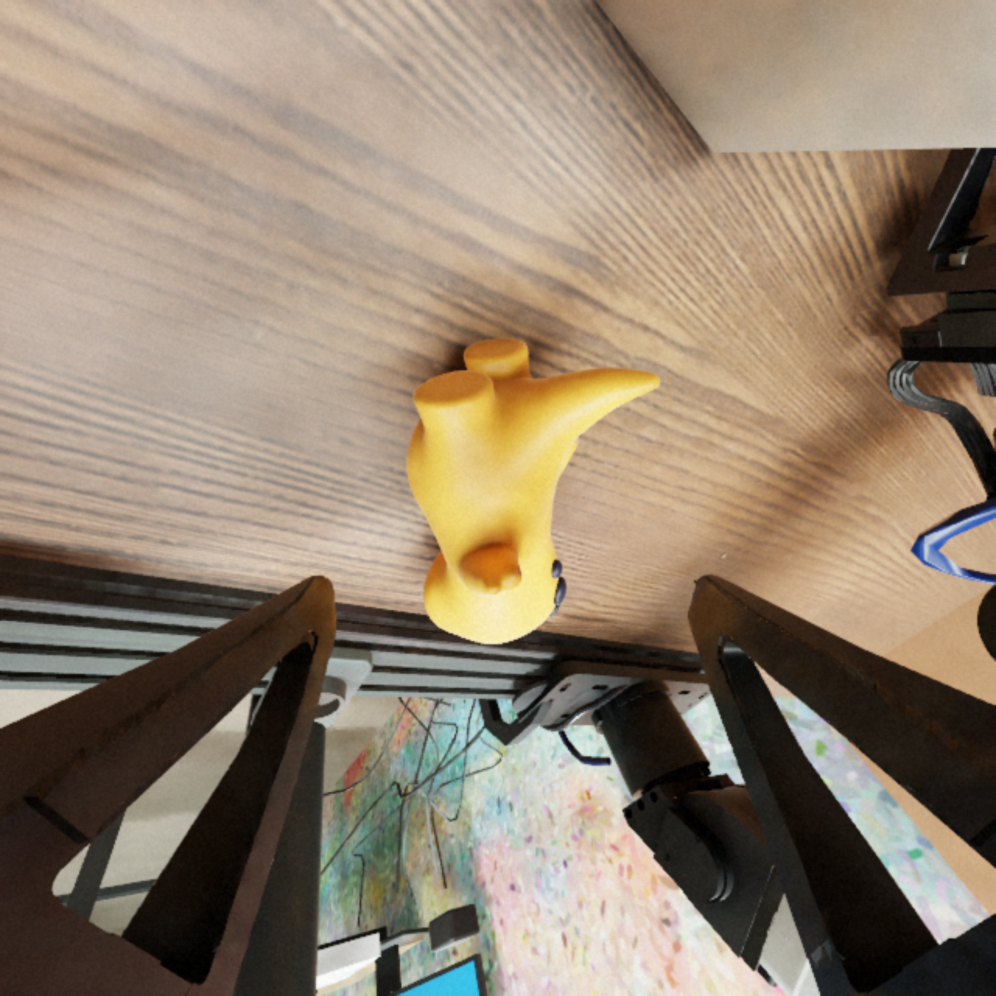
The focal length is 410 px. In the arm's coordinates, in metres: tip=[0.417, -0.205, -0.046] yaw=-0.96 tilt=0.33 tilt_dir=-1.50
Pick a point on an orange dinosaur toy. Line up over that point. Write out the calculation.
Orange dinosaur toy: pixel (497, 470)
Going straight down, the gripper lands at: (477, 504)
Gap right in the picture: about 0.007 m
Gap up in the picture: about 0.011 m
Picture right, in the arm's axes = (cos(yaw), sin(yaw)) = (cos(-0.96), sin(-0.96)) = (0.574, -0.819)
Picture up, in the arm's axes = (-sin(yaw), cos(yaw)) = (0.819, 0.574)
Move = gap right * picture right + gap up * picture up = 0.007 * (0.574, -0.819) + 0.011 * (0.819, 0.574) = (0.013, 0.001) m
New position = tip + move = (0.417, -0.205) + (0.013, 0.001) = (0.430, -0.204) m
Distance to move = sqrt(0.013^2 + 0.001^2) = 0.013 m
Already lined up (within 0.02 m)? 0.013 < 0.02, so yes
